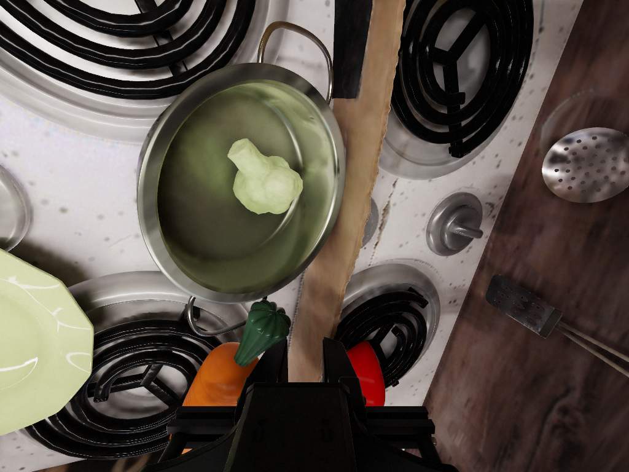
Input: Say the depth of the skimmer ladle at 588,165. A rough figure will do.
Output: 0.18 meters
Input: In the camera on the hand, the skimmer ladle at 588,165 is how much up or down from the gripper center line? A rough figure will do.
Output: up 0.11 meters
Input: Robot, is the dark grey slotted spatula at 548,323 under 0.4 meters from your finger tips? Answer yes or no.
Output: yes
Input: Are my finger tips less than 0.4 meters off from the point at 405,394? Answer yes or no.
Output: yes
Input: relative position of the point at 503,16 wrt fingertips in gripper coords
A rough figure will do.
Output: right 0.11 meters, up 0.18 meters, forward 0.04 meters
Input: Does the end effector have to travel left to line up with the skimmer ladle at 588,165? Answer yes or no.
Output: no
Input: In which lateral direction, left or right, does the point at 268,298 sit relative to the gripper?
Output: left
Input: gripper cam: up or down to line up with the point at 268,298?
Output: up
